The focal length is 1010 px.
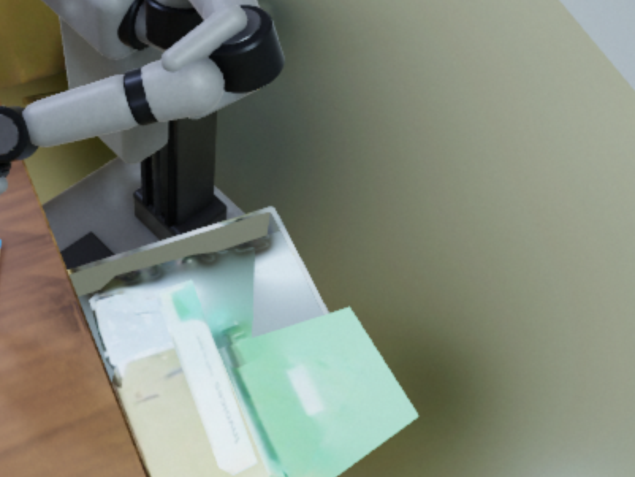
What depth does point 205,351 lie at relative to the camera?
138.5 centimetres

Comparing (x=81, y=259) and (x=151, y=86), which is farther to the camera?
(x=81, y=259)

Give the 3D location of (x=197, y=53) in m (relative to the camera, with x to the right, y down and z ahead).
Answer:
(-0.133, -0.204, 1.110)

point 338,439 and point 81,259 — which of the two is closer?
point 338,439

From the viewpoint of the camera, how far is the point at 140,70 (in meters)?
1.128

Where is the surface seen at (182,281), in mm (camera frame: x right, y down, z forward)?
(-195, 62, 1471)

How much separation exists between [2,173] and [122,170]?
1.037 meters

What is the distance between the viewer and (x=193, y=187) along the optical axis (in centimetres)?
198.0

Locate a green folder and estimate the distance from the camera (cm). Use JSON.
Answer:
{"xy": [322, 428], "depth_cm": 135.8}

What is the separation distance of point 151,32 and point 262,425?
0.550 metres

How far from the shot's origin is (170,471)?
1.308 meters

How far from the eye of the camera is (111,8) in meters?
1.362

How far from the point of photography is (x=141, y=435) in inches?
52.39

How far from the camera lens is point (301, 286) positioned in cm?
149.1

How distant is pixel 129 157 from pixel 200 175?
29.8 centimetres

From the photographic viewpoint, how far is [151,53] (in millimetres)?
1510

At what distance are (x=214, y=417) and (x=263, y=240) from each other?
1.005ft

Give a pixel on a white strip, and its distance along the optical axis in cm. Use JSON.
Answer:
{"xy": [181, 308], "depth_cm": 141.9}

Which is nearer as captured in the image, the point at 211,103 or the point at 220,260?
the point at 211,103
